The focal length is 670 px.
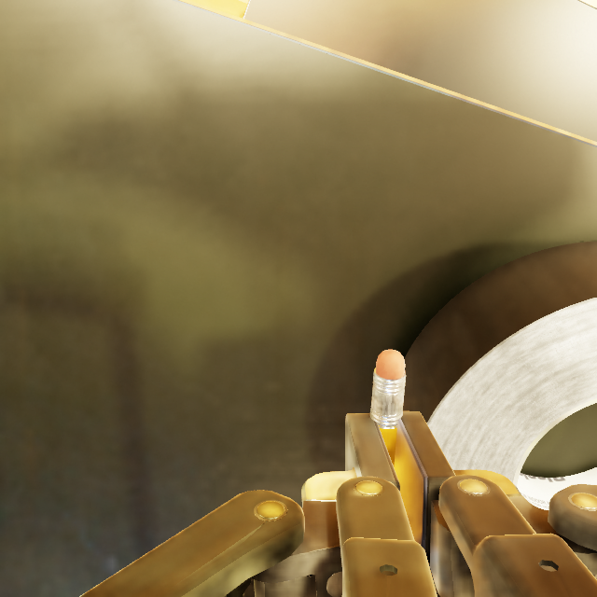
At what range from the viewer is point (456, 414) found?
23.2 cm

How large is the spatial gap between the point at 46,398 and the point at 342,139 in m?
0.161

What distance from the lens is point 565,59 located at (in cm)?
50.5

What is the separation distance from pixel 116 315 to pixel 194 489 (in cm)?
9.1

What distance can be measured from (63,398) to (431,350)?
15.2cm

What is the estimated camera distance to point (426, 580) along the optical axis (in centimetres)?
8.8

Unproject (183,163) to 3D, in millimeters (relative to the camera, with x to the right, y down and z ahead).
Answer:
(-41, -48, 238)

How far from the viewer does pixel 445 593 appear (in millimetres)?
124

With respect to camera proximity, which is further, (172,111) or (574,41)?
(574,41)

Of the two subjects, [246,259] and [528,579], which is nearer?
[528,579]

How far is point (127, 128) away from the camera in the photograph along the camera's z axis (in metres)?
0.232

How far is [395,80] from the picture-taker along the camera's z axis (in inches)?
9.04

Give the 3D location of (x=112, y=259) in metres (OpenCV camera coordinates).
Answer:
(-0.071, -0.015, 0.253)

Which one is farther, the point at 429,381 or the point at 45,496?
the point at 45,496

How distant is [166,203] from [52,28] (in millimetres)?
68

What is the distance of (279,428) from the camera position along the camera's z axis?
288 millimetres

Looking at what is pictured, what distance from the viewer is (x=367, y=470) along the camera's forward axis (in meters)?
0.134
